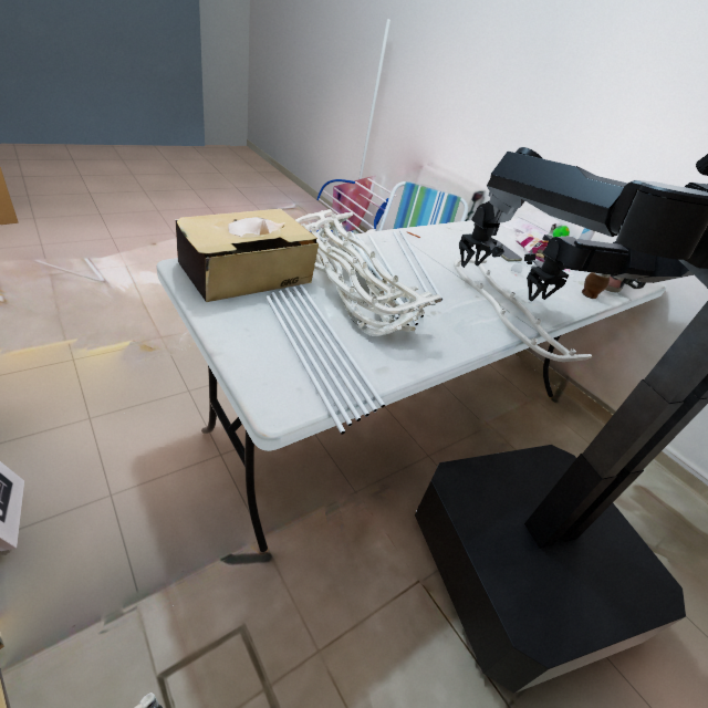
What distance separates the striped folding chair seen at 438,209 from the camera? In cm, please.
It's about 229.0 cm away.
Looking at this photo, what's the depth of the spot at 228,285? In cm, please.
Maybe 112.4 cm.
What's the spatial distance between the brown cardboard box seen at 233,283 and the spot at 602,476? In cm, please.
Somewhere around 104.8 cm.
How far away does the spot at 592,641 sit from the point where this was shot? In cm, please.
I'd say 109.9 cm.
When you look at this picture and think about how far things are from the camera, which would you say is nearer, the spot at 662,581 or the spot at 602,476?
Should be the spot at 602,476.
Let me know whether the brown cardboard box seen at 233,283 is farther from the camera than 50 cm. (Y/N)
Y.
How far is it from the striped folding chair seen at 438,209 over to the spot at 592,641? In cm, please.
It comes to 192.2 cm.
